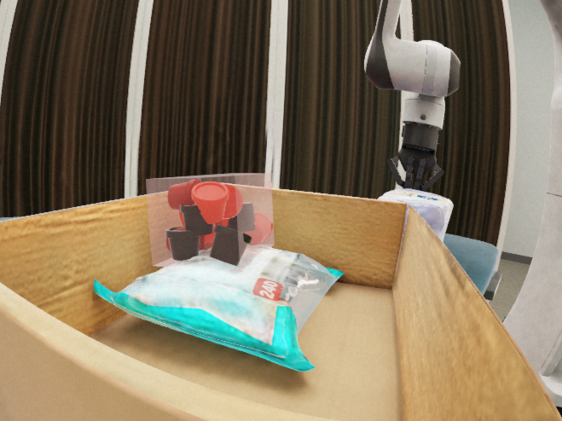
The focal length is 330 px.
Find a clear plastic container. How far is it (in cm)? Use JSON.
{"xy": [218, 205], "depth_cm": 25.4}
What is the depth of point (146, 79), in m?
1.080
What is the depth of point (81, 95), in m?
0.926
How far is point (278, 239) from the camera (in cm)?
41.6
